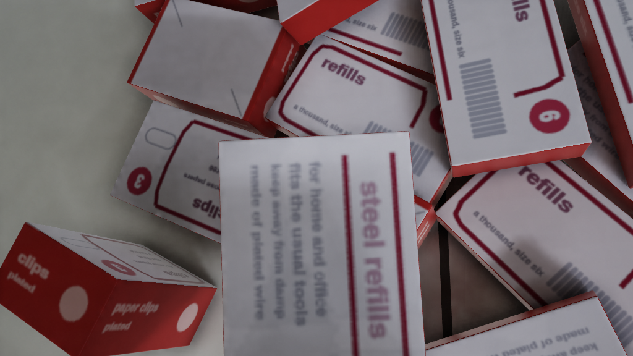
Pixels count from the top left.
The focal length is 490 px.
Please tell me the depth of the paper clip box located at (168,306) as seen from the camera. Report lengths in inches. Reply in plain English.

It's roughly 6.0 inches from the lens.

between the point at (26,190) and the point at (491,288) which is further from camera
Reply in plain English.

the point at (26,190)

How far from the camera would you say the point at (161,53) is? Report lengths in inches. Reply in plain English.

Looks like 7.2 inches.

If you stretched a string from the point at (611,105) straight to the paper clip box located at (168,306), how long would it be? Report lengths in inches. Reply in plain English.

~5.6 inches

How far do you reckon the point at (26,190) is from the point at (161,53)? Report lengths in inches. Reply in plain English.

Looks like 3.6 inches.

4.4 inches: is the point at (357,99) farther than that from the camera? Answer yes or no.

yes

